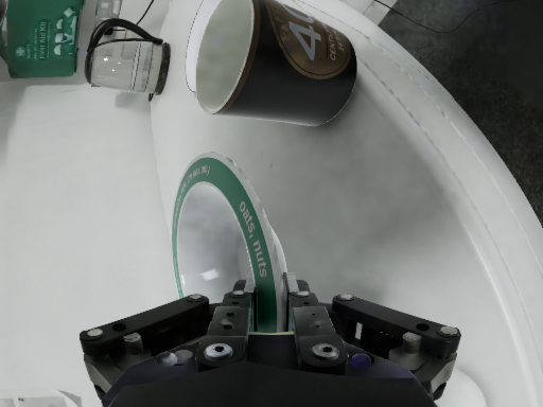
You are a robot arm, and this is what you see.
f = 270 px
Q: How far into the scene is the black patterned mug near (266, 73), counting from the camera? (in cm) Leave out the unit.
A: 14.1
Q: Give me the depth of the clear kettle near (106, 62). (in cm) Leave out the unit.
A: 55.6
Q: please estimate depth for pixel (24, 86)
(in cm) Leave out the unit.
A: 64.1
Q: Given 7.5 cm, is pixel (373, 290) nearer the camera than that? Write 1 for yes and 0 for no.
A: 0
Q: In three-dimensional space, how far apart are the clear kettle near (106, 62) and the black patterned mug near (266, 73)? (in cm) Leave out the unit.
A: 66.5
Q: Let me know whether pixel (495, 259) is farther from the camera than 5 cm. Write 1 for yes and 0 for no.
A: 1
